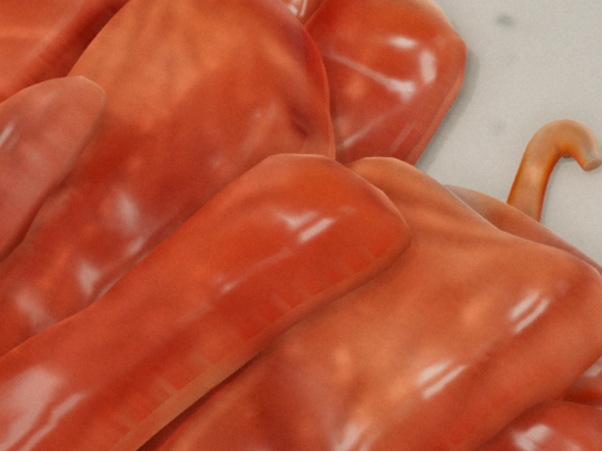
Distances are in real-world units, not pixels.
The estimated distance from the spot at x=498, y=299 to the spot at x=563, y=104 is 0.06 meters.
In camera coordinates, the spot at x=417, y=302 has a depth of 0.36 meters.
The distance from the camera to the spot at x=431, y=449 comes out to 0.35 meters.
